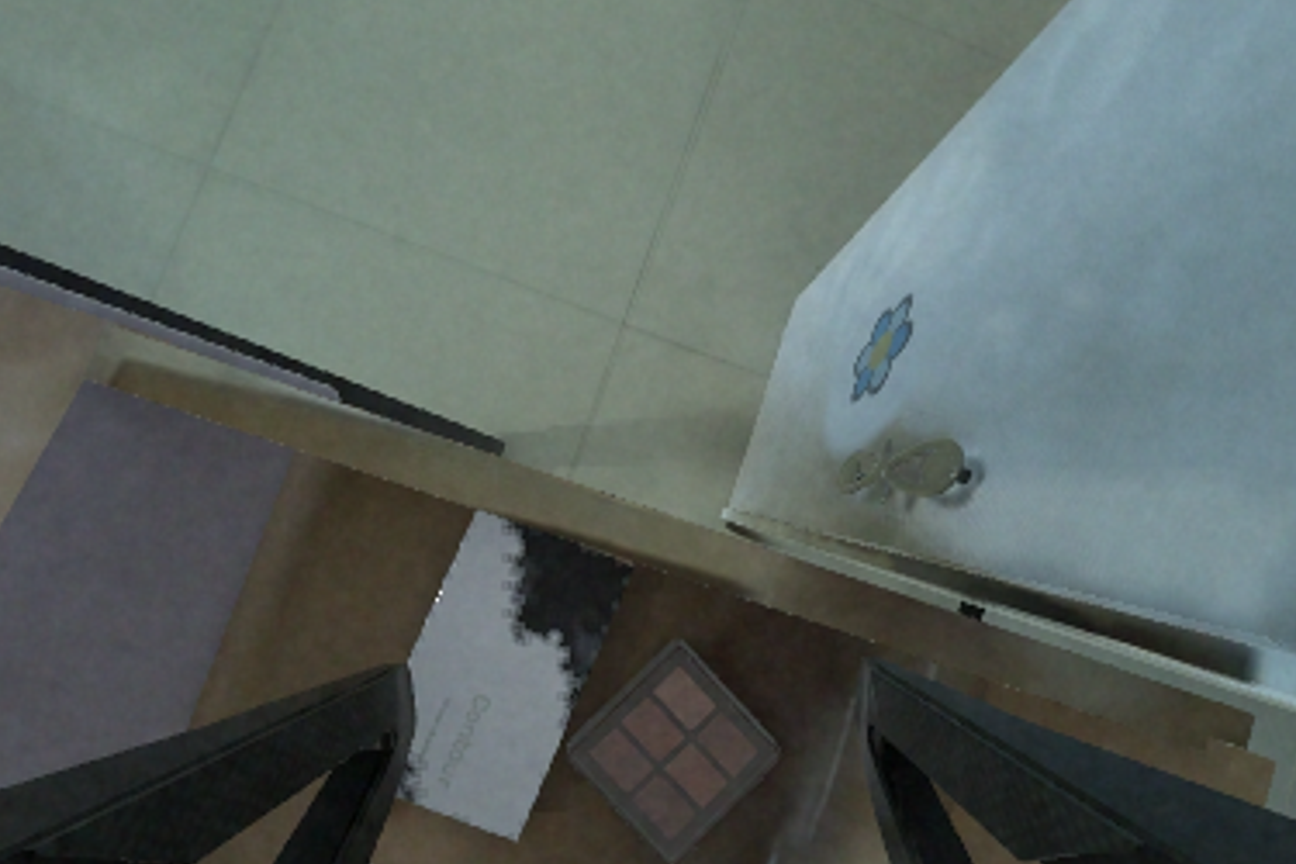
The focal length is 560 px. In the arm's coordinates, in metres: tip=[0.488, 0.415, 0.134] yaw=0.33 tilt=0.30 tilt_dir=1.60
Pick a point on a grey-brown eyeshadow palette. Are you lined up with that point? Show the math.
Grey-brown eyeshadow palette: at (668, 751)
Where the gripper would land: (630, 588)
Gap right in the picture ≈ 0.014 m
Gap up in the picture ≈ -0.055 m
Picture right, in the arm's axes = (cos(yaw), sin(yaw)) = (cos(0.33), sin(0.33)) = (0.946, 0.324)
Picture up, in the arm's axes = (-sin(yaw), cos(yaw)) = (-0.324, 0.946)
Move = gap right × picture right + gap up × picture up = 0.014 × (0.946, 0.324) + (-0.055) × (-0.324, 0.946) = (0.031, -0.047) m
New position = tip + move = (0.488, 0.415) + (0.031, -0.047) = (0.519, 0.368) m
Distance to move = √(0.031² + (-0.047)²) = 0.056 m
Lined up (within 0.02 m)? 0.056 ≥ 0.02, so no
